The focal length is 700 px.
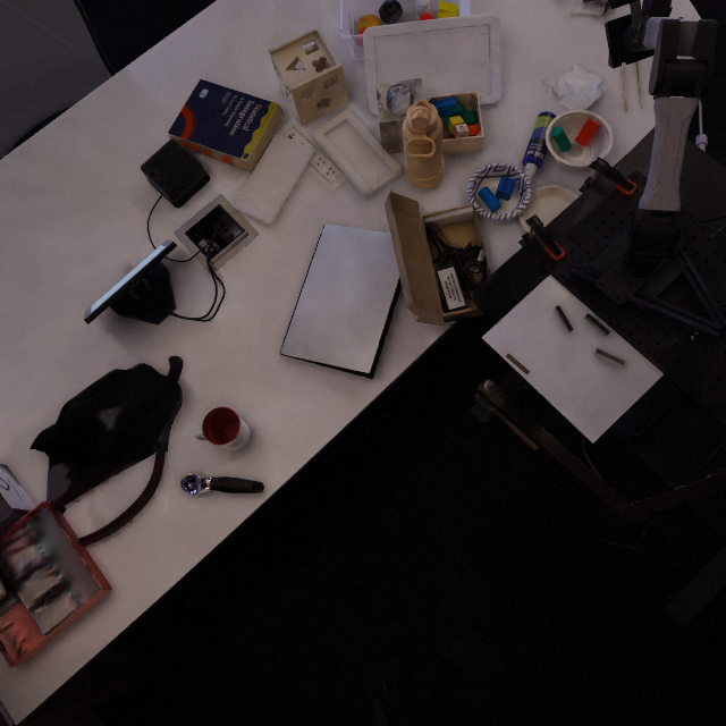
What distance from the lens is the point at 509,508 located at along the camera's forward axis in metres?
2.199

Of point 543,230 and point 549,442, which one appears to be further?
point 543,230

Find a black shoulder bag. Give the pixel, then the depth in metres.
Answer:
(140, 421), 1.586 metres

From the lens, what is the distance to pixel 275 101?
72.21 inches

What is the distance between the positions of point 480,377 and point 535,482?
1.268ft

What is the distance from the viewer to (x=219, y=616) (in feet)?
7.218

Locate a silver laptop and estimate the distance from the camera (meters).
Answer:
[349, 288], 1.614 meters

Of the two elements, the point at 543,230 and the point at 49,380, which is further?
the point at 49,380

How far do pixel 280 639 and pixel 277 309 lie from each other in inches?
43.54

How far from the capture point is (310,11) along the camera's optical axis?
1906mm

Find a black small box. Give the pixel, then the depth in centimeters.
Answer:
(172,160), 173.1 centimeters

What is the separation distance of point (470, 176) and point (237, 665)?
5.251ft

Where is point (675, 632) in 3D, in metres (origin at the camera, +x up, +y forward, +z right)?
(-0.793, 2.048, 0.920)

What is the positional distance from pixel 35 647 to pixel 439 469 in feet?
4.121

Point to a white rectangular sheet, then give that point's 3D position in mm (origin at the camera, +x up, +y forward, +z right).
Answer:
(587, 353), at (19, 1392, 448)

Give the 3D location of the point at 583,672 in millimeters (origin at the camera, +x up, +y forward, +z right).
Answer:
(-908, 2044, 648)

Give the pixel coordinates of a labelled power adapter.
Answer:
(453, 283)

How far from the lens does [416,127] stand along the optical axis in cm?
145.3

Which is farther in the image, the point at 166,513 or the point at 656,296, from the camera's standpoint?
the point at 166,513

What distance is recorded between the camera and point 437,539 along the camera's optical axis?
219.6 cm

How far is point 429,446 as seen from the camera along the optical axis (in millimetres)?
2283

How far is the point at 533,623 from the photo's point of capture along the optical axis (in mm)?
2096

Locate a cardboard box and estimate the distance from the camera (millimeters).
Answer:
(402, 224), 1584 millimeters
